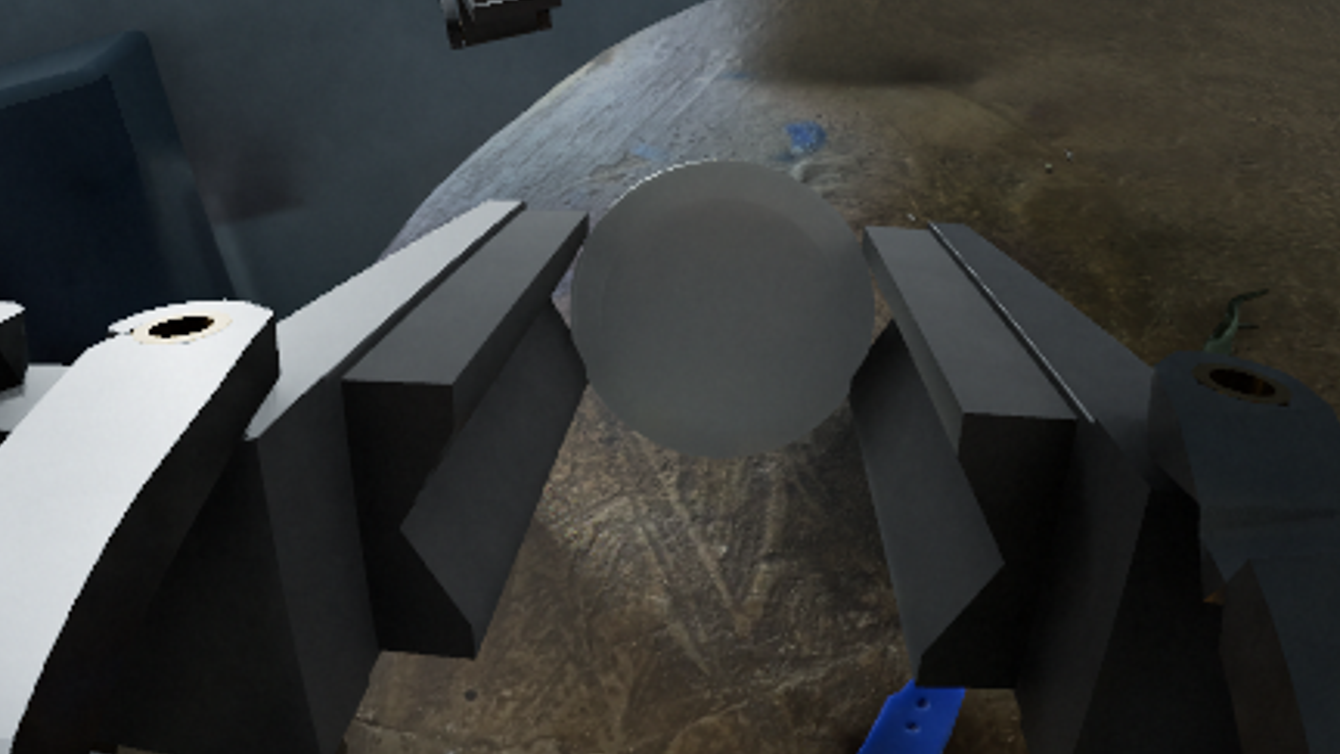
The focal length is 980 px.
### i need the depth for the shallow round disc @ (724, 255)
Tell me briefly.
Depth: 4 inches.

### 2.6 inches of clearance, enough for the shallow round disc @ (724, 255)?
yes

